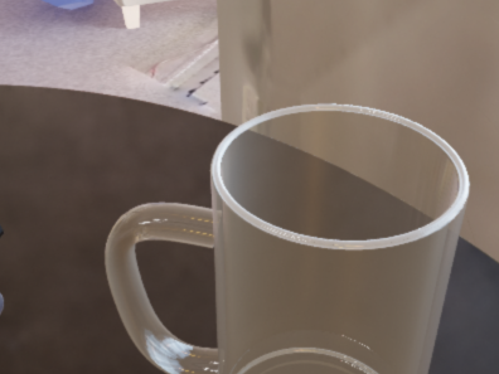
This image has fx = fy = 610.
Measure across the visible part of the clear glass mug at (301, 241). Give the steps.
Real span ≈ 12.3 cm
Edge pixels: (107, 241), (457, 241)
Span in the image = 457 - 107 = 350 px
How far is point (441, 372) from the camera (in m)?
0.319
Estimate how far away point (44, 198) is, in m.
0.459
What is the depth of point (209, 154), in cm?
50.4
